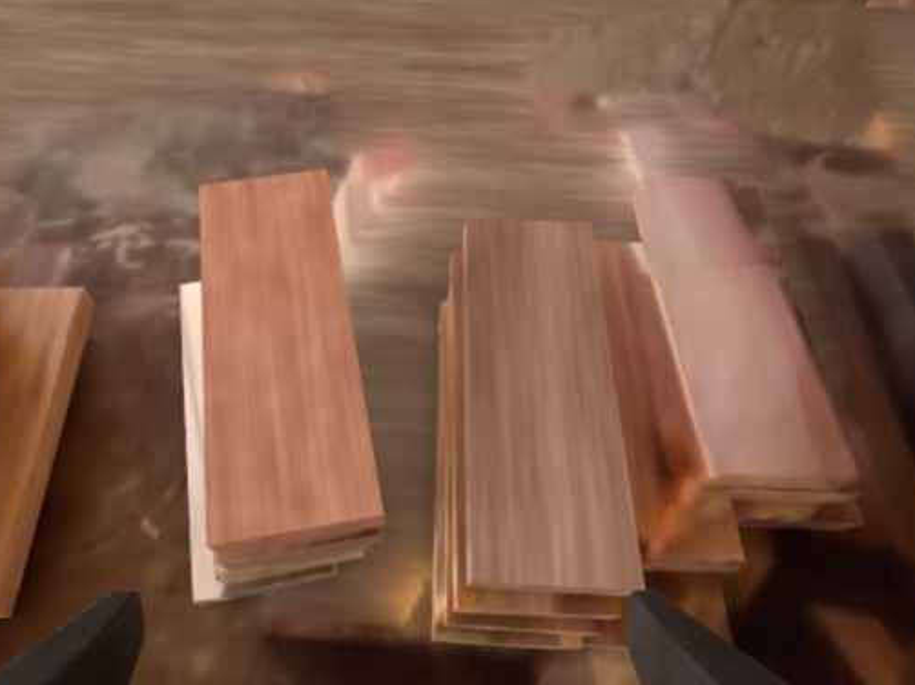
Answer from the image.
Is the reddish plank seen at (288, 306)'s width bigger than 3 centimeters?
yep
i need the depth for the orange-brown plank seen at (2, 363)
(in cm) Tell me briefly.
About 36.8 centimeters.
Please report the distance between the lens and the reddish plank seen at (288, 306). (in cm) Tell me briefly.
It's roughly 29.4 centimeters from the lens.
